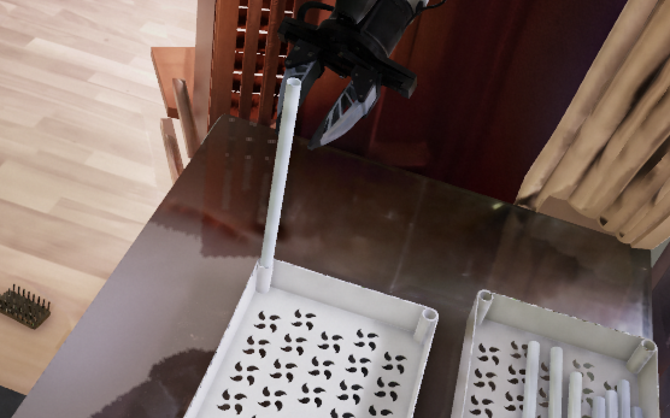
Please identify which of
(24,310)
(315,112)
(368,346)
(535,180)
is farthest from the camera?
(24,310)

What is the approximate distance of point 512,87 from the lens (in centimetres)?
115.2

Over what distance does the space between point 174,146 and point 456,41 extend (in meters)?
0.731

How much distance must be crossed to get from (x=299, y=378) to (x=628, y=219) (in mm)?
458

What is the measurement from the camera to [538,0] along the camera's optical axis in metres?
1.054

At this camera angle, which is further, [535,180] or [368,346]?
[535,180]

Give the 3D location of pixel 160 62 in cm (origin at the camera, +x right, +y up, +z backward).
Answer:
(-34.5, 29.2, -157.8)

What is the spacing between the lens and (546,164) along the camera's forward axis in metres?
1.000

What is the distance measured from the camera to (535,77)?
1.149 meters

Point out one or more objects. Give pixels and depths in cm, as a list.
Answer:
- white pole (278, 177): 75.6 cm

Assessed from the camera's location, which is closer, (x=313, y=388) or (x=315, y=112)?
(x=313, y=388)

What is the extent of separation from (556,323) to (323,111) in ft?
1.435

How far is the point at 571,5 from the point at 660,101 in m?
0.316

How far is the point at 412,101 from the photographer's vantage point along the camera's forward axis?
3.702ft

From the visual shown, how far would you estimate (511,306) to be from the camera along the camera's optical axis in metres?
0.873

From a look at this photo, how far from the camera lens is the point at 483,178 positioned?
1.277 meters

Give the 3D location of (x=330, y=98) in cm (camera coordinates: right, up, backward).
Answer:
(-0.6, 15.2, -108.9)

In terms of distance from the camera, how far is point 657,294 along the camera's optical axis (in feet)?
3.387
